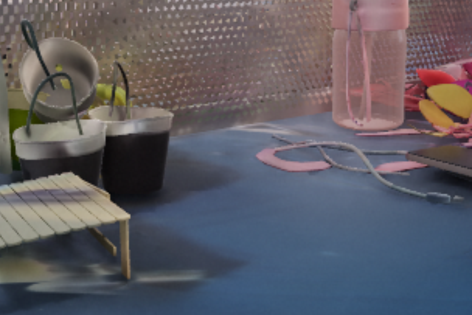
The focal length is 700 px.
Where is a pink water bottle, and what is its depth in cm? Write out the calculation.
Pixel: (390, 76)
Opposite edges: (332, 79), (405, 79)
Size in pixels = 405 - 332 = 73 px
Real size ~ 8.3 cm
Depth = focal length * real size / size in pixels = 700 * 8.3 / 73 = 79.6 cm
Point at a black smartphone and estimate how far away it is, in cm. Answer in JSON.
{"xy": [460, 155], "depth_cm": 62.6}
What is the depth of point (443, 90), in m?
0.811
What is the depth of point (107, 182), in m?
0.610
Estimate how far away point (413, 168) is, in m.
0.666
